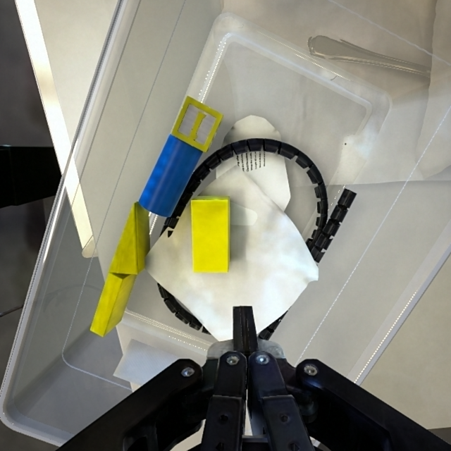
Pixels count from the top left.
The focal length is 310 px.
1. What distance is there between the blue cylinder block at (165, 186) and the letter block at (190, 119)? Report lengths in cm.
Around 5.2 centimeters.
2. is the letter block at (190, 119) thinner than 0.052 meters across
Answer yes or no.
yes
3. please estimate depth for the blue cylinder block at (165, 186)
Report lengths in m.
0.232 meters.
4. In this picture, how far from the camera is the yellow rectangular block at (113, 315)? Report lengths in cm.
Roughly 26.9 centimeters.
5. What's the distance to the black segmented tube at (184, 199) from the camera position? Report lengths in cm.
That's 25.5 centimeters.
